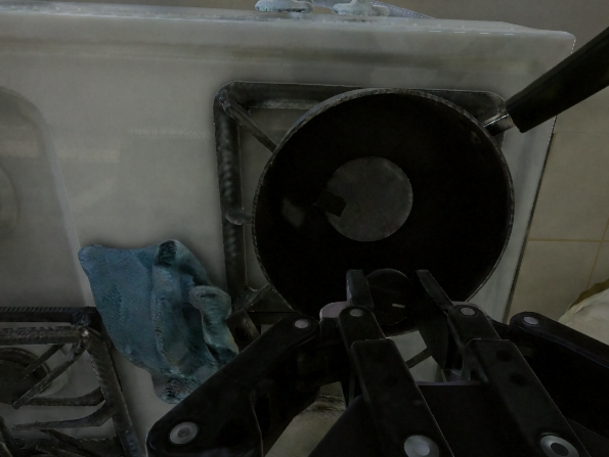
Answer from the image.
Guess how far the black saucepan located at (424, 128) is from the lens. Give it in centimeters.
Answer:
It's 30.8 cm away.
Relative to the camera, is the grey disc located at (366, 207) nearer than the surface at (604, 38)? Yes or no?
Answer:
No.
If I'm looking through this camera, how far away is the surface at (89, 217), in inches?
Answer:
Close to 15.1 in.
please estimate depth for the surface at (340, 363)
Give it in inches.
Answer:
Maybe 4.6 in.
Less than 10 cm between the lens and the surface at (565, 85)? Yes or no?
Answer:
No.
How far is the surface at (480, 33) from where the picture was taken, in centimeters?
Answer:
Somewhere near 30.2 cm.
